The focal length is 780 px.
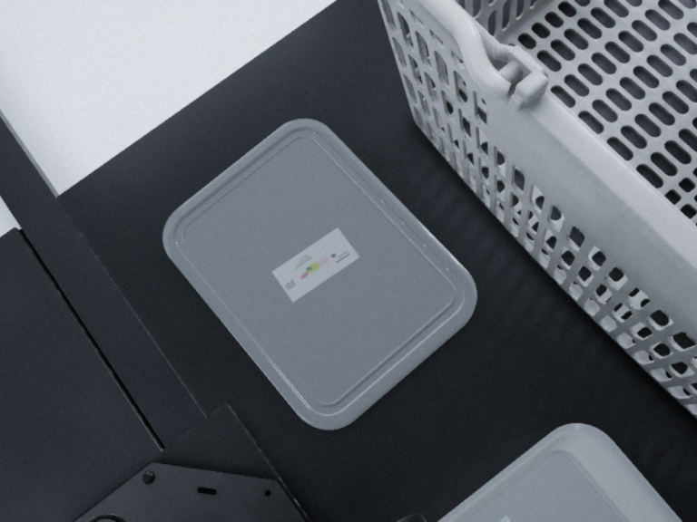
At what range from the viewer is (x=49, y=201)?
59.2 cm

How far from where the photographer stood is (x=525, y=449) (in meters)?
0.513

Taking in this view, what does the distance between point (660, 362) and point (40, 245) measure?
0.440 meters

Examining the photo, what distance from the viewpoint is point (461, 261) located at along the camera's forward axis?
55.5cm

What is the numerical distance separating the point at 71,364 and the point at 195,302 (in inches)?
3.90

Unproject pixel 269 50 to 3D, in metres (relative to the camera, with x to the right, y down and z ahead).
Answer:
(-0.063, -0.168, 0.619)

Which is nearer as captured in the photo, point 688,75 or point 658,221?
point 658,221

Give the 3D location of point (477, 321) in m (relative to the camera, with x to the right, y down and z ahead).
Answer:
(0.089, 0.042, 0.541)

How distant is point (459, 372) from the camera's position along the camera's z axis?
1.741 ft

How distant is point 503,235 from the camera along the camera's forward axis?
0.558 m

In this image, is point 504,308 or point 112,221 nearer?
point 504,308

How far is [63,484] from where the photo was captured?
0.526 meters

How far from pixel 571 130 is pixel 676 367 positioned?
265 mm

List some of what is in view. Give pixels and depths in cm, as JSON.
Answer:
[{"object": "grey basket", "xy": [696, 303], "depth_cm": 36.2}]

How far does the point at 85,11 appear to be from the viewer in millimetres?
677

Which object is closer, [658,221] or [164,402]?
[658,221]

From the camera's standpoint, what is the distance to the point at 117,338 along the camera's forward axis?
55.4cm
